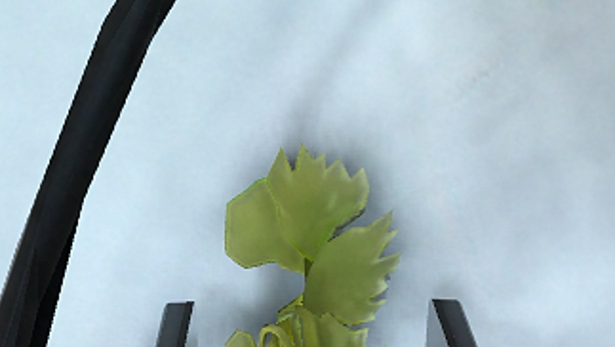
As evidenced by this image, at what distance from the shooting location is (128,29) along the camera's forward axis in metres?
0.08

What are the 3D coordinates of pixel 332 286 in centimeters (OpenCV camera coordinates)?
(0.6, 2.7, 19.1)

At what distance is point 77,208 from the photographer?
0.277 ft

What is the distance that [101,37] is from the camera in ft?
0.27

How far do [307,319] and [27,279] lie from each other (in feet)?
0.40

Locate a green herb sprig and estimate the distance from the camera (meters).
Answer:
[297, 235], 0.194 meters

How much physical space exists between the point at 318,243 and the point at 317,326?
0.068 ft

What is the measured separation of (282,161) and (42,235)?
105 millimetres

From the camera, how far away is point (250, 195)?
7.62 inches

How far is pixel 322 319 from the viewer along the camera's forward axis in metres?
0.20

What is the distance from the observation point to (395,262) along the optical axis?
0.619 ft

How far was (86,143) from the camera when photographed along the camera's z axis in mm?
83

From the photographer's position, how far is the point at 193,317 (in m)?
0.18

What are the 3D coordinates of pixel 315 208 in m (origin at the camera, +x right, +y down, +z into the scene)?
(0.002, 0.008, 0.190)
